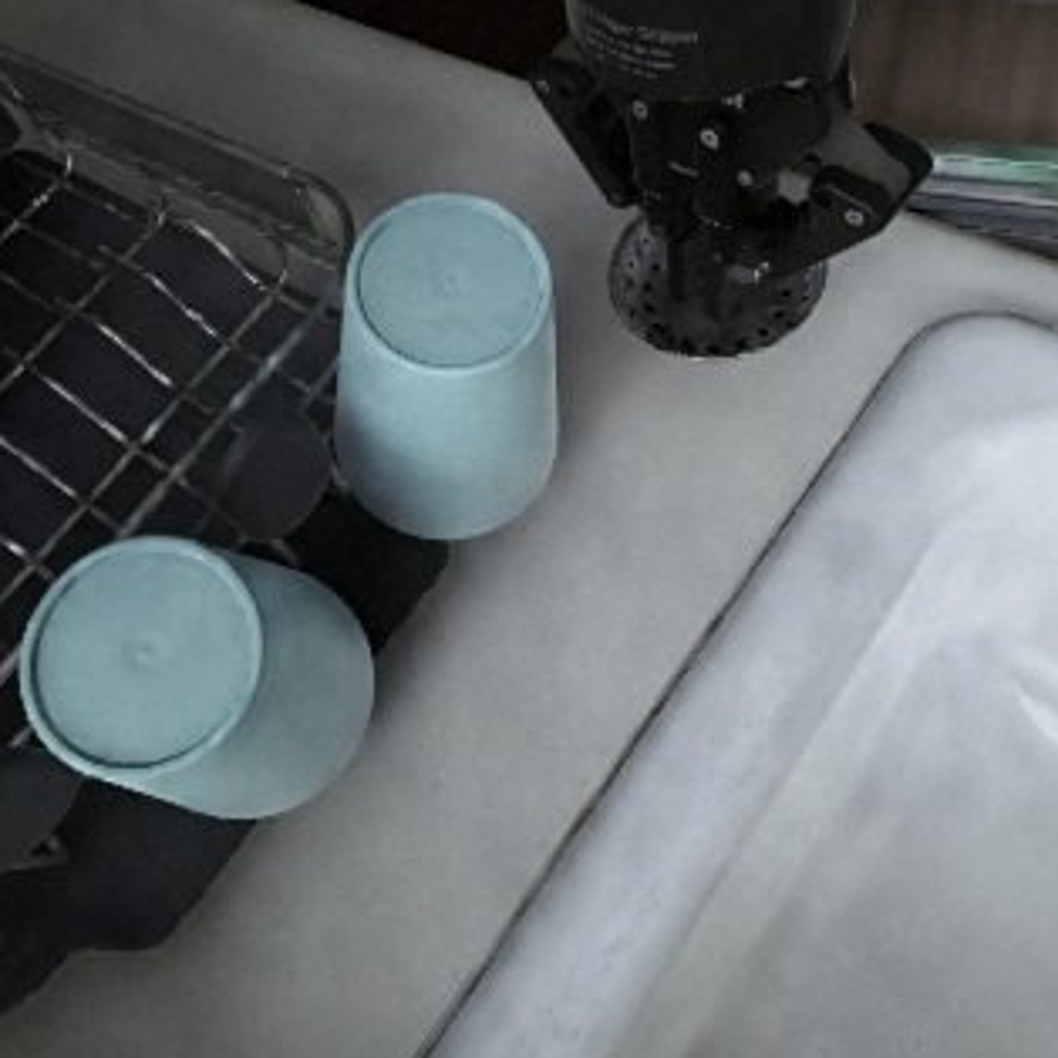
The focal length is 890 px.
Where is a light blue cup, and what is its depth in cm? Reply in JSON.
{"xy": [463, 288], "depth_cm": 23.7}
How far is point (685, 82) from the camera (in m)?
0.221
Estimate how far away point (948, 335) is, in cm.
35.5
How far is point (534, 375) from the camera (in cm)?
25.1
